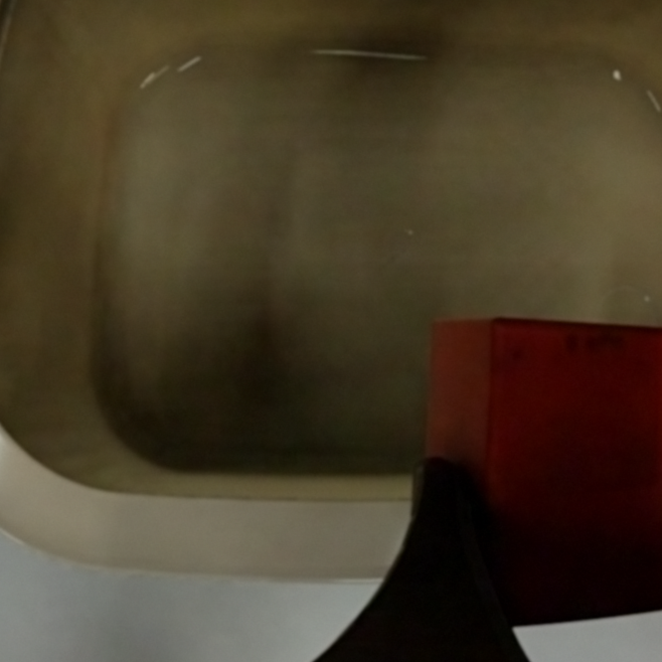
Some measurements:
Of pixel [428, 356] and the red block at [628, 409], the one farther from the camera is pixel [428, 356].
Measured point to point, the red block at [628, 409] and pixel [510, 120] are 0.262 metres apart.
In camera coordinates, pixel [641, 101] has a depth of 0.325 metres.
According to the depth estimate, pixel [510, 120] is 0.322 metres from the camera.
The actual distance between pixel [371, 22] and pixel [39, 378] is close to 0.233 metres.
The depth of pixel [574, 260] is 0.309 metres.
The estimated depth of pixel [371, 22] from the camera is 0.309 metres.
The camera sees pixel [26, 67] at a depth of 0.221 metres.
